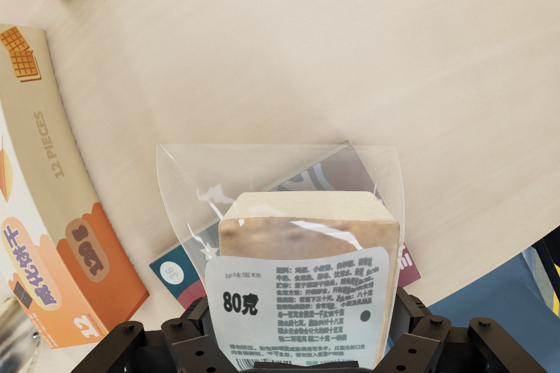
From the jaws, how far left or right is the silver metal pitcher? Give it in inches. Round it.

Left 11 inches

